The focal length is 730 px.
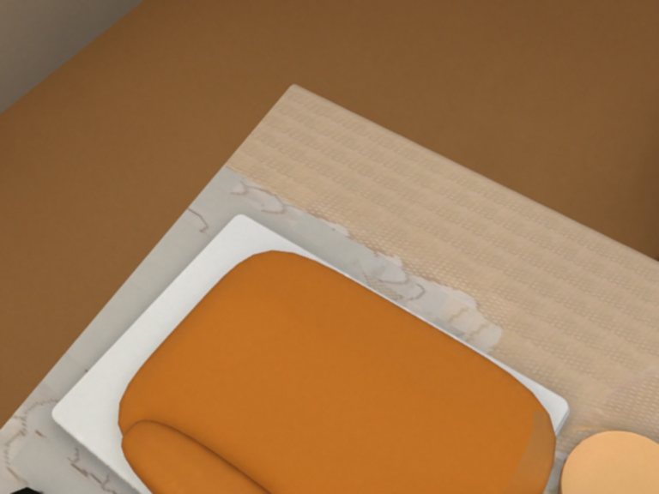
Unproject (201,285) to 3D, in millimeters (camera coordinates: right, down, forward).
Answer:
(-110, 33, 622)

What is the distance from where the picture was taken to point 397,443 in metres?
0.495

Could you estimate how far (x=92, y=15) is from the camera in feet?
6.509

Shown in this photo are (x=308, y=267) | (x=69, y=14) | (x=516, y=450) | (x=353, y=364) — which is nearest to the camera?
(x=516, y=450)

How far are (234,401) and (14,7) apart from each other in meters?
1.604

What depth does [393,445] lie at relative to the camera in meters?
0.495

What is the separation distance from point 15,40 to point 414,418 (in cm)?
169.9

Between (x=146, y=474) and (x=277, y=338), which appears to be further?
(x=277, y=338)

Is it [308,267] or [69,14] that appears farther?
[69,14]

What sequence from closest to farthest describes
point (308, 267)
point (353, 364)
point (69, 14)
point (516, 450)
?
point (516, 450)
point (353, 364)
point (308, 267)
point (69, 14)

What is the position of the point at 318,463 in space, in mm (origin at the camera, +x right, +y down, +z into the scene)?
(-7, 147, 493)

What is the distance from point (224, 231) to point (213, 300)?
9.2 centimetres

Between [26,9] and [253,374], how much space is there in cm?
161.1

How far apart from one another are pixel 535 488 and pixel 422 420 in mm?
84

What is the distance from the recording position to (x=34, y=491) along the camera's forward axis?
0.533m

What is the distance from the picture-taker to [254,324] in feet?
1.833

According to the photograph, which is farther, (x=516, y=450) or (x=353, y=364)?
(x=353, y=364)

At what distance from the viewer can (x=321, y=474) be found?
48.9 centimetres

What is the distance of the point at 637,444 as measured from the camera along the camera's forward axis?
51.9cm

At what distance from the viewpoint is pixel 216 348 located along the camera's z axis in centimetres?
55.1

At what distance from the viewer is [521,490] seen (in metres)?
0.476

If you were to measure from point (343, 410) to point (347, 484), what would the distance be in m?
0.052

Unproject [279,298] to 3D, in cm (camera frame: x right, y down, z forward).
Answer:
(-3.9, 4.0, 57.0)
